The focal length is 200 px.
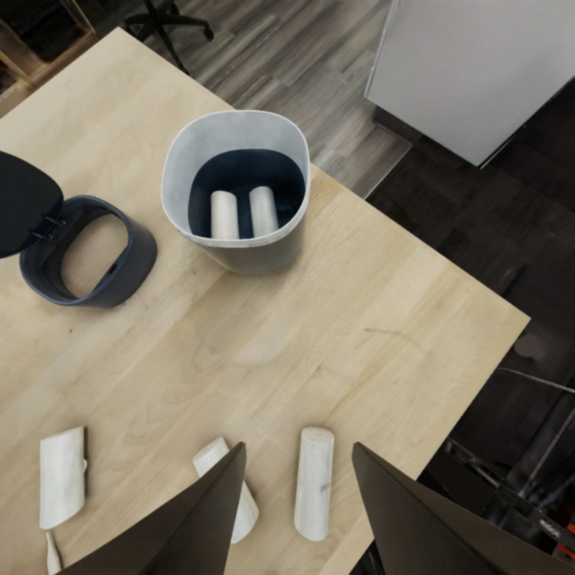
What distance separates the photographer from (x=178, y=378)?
0.804 ft

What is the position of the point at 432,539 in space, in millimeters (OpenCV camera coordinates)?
(33, 57, 45)

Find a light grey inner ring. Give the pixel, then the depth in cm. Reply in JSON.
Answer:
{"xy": [244, 130], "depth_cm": 20.4}

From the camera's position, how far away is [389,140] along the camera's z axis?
128.5cm

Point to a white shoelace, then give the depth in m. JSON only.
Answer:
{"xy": [55, 567], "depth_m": 0.209}

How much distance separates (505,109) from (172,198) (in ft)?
5.026

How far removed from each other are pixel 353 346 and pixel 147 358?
0.256 metres

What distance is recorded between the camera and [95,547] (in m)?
0.216

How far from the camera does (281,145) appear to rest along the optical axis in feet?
0.694

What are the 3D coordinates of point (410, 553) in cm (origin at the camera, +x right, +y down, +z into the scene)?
(3.2, 7.0, 5.3)

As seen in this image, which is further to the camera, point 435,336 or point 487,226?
point 487,226

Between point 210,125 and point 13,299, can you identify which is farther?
point 13,299

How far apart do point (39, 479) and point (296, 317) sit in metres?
0.352

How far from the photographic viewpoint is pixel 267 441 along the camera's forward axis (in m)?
0.227

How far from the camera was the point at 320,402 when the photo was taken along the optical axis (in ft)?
0.759

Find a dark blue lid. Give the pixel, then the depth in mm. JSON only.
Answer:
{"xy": [46, 239], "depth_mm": 247}

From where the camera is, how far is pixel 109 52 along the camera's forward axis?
14.18 inches

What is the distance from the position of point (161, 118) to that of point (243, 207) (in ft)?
0.728

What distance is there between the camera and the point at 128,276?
0.809 ft

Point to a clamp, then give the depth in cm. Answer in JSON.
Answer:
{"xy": [549, 525], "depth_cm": 18.4}
